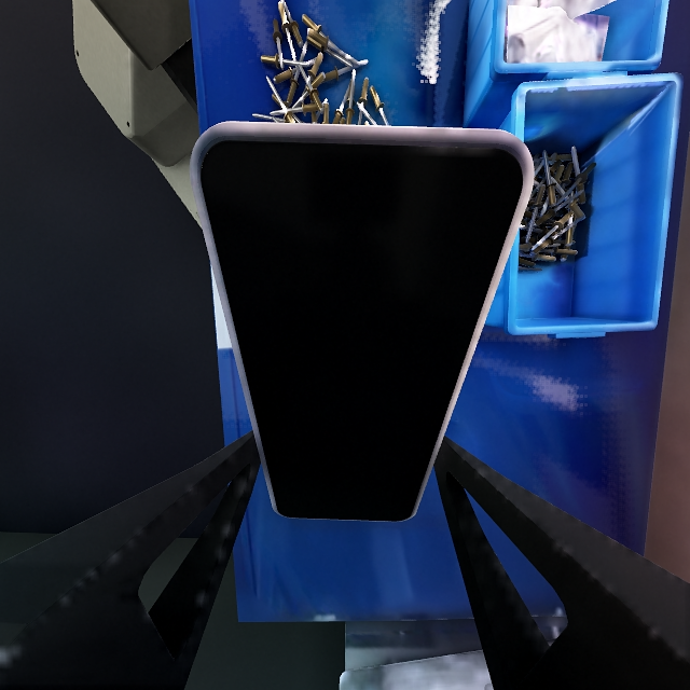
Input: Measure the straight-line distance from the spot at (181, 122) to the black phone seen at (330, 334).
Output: About 85.7 centimeters.
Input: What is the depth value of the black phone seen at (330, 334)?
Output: About 6.9 centimeters.
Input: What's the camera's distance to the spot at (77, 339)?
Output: About 97.1 centimeters.
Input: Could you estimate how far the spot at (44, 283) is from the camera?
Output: About 94.8 centimeters.
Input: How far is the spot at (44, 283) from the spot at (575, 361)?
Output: About 165.6 centimeters.
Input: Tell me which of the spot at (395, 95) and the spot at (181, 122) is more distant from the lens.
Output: The spot at (181, 122).
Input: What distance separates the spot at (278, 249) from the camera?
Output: About 5.8 centimeters.
